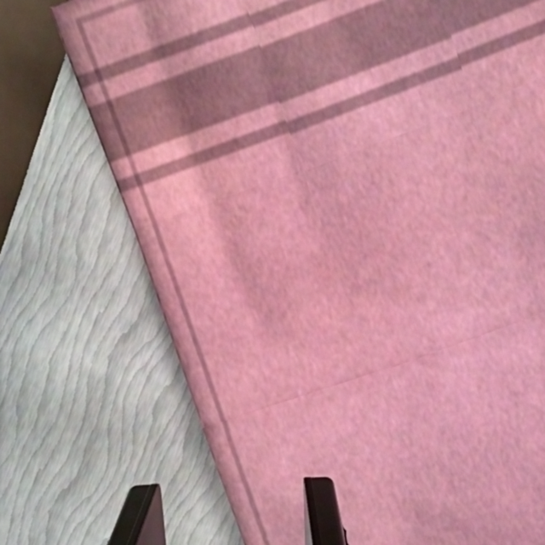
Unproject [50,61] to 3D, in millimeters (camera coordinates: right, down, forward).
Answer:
(-101, -96, 296)

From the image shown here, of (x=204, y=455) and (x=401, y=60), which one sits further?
(x=204, y=455)

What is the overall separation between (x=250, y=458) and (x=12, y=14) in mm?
223

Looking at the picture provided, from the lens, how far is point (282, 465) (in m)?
0.22

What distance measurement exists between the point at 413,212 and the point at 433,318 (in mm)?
37

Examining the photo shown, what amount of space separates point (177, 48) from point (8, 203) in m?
0.13

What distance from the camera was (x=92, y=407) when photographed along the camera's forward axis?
239 mm

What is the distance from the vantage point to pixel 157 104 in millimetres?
222

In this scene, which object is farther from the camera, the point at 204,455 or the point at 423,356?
the point at 204,455

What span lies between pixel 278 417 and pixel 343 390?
0.080 feet

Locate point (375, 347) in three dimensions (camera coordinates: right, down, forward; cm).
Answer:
(3.6, 2.6, 22.3)

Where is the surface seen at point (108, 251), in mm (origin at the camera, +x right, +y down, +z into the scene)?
(-59, -7, 232)

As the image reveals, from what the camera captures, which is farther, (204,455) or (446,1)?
(204,455)

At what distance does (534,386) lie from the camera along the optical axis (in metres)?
0.22

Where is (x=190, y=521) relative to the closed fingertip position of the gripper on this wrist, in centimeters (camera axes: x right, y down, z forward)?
(-2.2, 3.3, 8.6)

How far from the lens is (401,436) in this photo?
0.22 metres

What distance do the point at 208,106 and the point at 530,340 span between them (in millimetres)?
135

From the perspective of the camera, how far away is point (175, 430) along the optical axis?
241 mm

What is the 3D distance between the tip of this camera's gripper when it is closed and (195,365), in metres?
0.07

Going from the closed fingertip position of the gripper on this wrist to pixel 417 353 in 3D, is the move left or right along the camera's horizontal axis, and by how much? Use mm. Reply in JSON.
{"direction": "right", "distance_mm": 59}

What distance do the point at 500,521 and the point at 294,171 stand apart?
0.466 feet

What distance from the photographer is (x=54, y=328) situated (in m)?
0.24

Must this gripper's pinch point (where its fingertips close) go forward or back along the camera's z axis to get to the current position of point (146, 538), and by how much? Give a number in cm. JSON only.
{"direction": "back", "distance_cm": 2.2}

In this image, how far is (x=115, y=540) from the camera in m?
0.13

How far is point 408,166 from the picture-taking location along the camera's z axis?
223 mm
